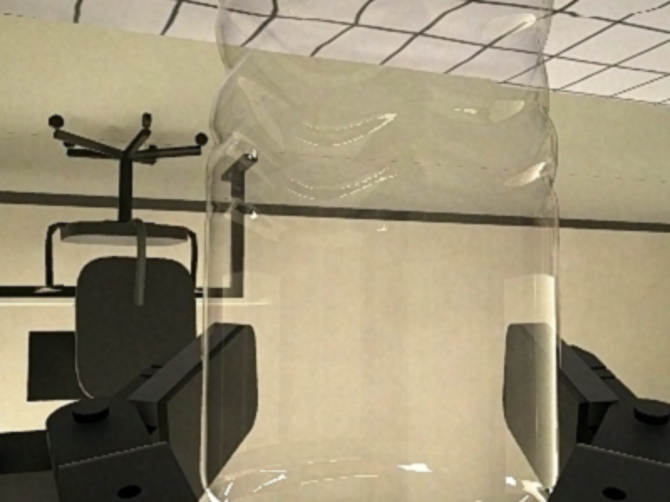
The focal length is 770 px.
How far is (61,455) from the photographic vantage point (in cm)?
10.0

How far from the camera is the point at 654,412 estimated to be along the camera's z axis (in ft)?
0.34

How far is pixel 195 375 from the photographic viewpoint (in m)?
0.12

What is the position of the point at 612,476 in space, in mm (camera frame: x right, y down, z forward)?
(31, 25, 83)

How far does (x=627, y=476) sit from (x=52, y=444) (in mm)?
72

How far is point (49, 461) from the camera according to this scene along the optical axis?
0.11 metres

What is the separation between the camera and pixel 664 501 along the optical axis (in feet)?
0.26

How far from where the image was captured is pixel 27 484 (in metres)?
0.11

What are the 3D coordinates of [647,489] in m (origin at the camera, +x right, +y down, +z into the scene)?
(0.034, 0.026, 0.080)

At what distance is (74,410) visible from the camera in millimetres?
108

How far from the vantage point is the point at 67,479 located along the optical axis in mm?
85

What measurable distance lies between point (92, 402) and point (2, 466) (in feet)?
0.05

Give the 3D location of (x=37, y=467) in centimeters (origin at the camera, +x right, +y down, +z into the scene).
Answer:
(-4.0, 2.9, 10.7)

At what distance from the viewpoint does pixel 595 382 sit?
11.9cm
